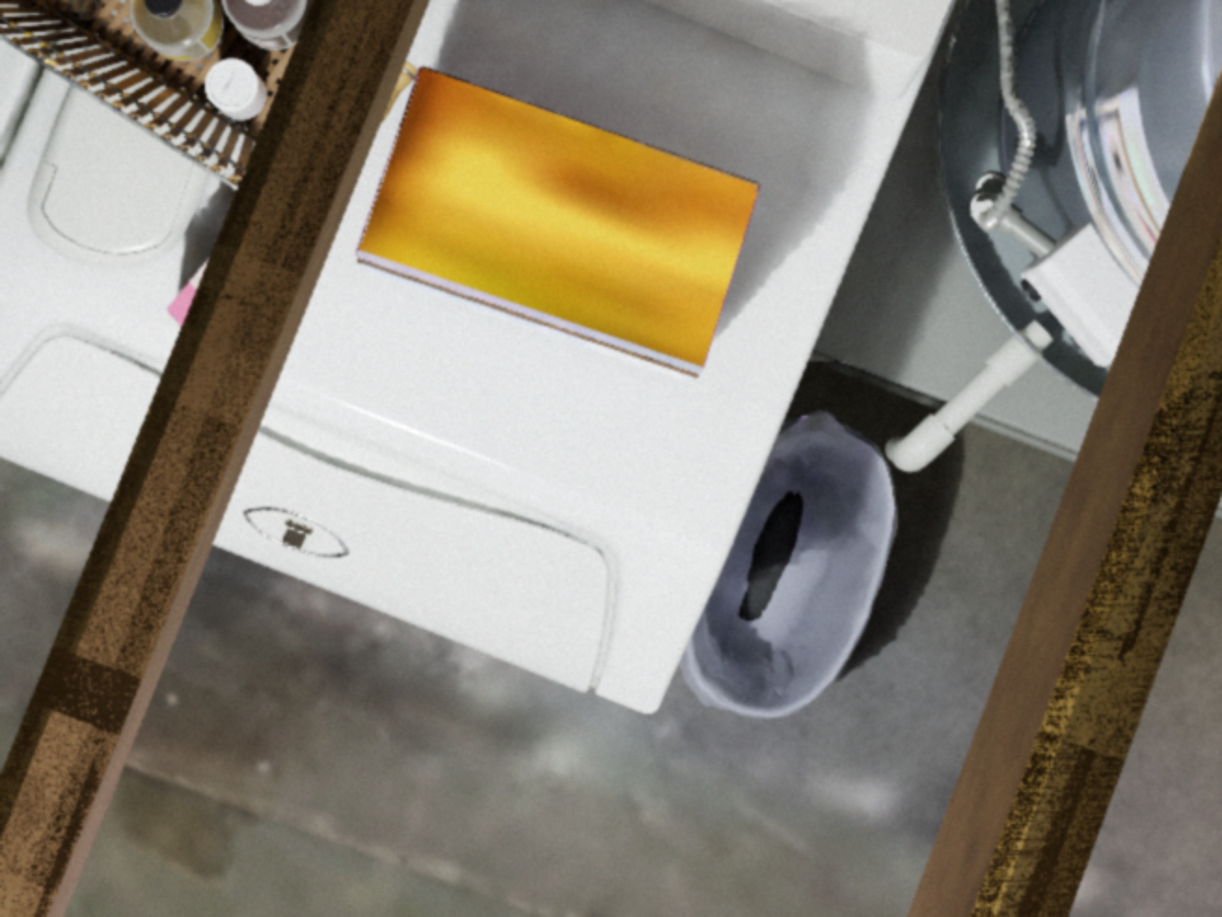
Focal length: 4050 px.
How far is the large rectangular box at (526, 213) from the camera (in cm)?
308.5
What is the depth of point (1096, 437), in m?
1.91
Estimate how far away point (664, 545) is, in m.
3.37
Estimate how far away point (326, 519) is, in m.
3.39
